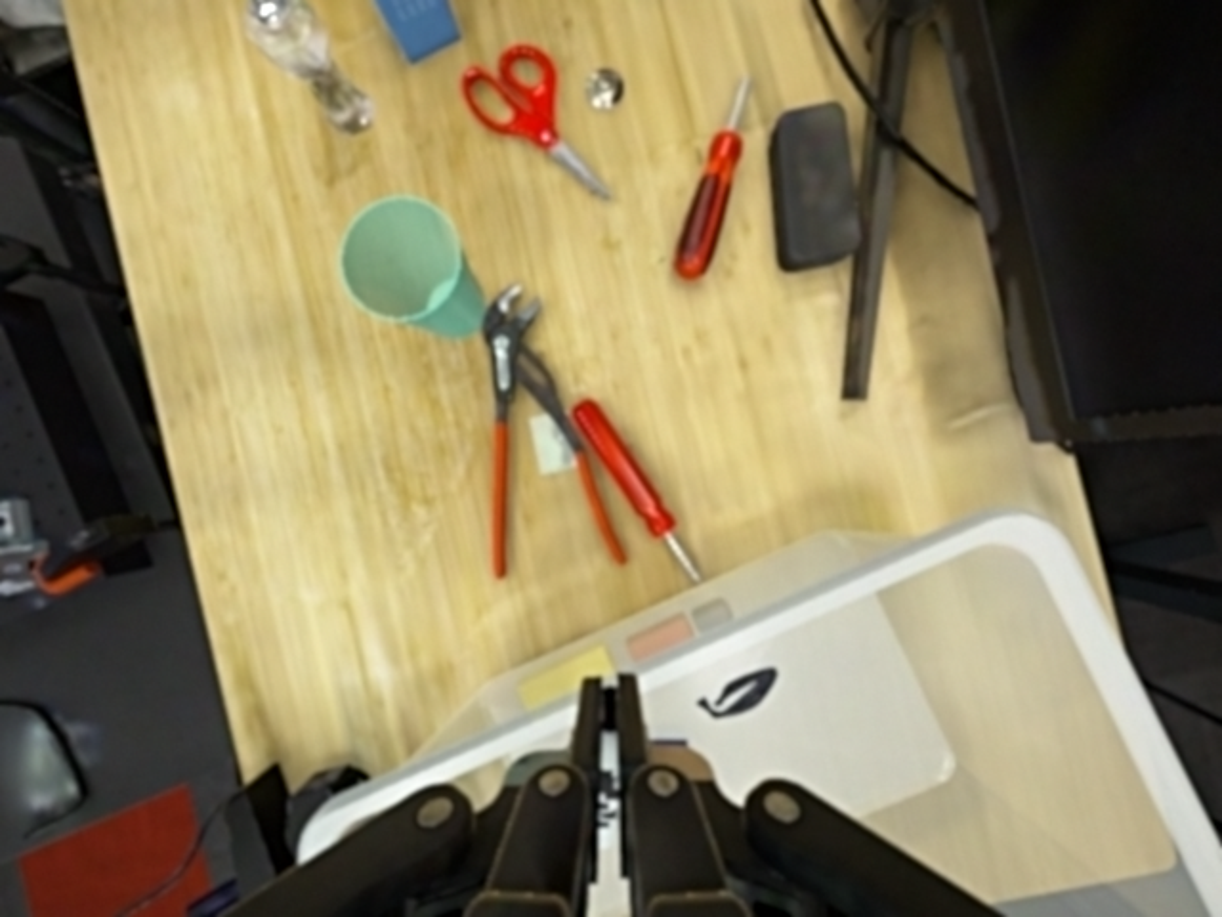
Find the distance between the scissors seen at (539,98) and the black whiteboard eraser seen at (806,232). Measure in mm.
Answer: 244 mm
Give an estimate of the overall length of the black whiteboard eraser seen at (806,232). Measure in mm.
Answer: 119 mm
